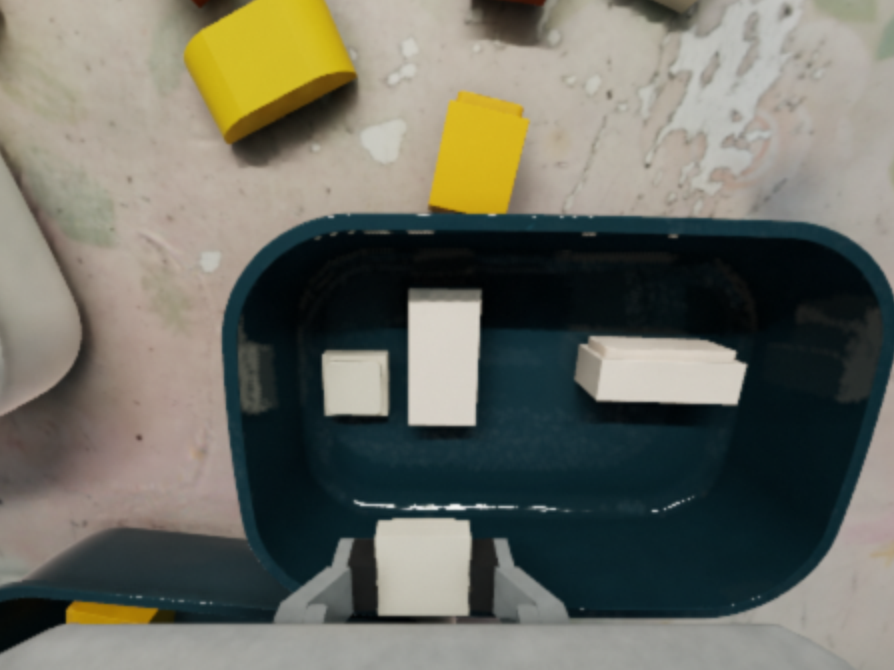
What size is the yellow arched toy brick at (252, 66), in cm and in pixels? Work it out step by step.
Physical size ~ 6.1 cm
Opposite edges: (200, 94), (334, 24)
Size in the image = sqrt((334 - 200)**2 + (94 - 24)**2) = 151 px
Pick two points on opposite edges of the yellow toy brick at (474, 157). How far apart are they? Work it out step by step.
Physical size ~ 3.1 cm
Opposite edges: (440, 148), (517, 168)
Size in the image = sqrt((517 - 440)**2 + (168 - 148)**2) = 80 px
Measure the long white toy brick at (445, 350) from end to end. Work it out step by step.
Physical size ~ 6.5 cm
Opposite edges: (445, 286), (445, 425)
Size in the image = 425 - 286 = 139 px
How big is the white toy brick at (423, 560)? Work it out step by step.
Physical size ~ 3.4 cm
Opposite edges: (423, 518), (423, 616)
Size in the image = 616 - 518 = 98 px
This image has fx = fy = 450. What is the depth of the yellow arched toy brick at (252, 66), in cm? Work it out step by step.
Depth = focal length * physical size / size in the image = 450 * 6.1 / 151 = 18.2 cm
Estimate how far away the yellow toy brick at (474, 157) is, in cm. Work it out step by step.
Depth = focal length * physical size / size in the image = 450 * 3.1 / 80 = 17.4 cm
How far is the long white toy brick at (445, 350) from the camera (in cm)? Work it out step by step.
Depth = focal length * physical size / size in the image = 450 * 6.5 / 139 = 21.0 cm
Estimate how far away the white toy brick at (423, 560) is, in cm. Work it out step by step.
Depth = focal length * physical size / size in the image = 450 * 3.4 / 98 = 15.6 cm
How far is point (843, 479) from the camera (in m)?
0.176
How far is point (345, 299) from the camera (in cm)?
21.8
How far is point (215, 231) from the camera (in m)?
0.212
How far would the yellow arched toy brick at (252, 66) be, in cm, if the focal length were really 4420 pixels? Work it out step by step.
Depth = focal length * physical size / size in the image = 4420 * 6.1 / 151 = 178.6 cm
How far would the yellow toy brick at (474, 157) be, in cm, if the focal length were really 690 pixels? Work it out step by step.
Depth = focal length * physical size / size in the image = 690 * 3.1 / 80 = 26.7 cm
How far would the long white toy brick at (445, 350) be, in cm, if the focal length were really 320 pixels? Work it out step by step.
Depth = focal length * physical size / size in the image = 320 * 6.5 / 139 = 15.0 cm
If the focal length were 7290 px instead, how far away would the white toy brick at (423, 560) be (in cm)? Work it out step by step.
Depth = focal length * physical size / size in the image = 7290 * 3.4 / 98 = 252.9 cm
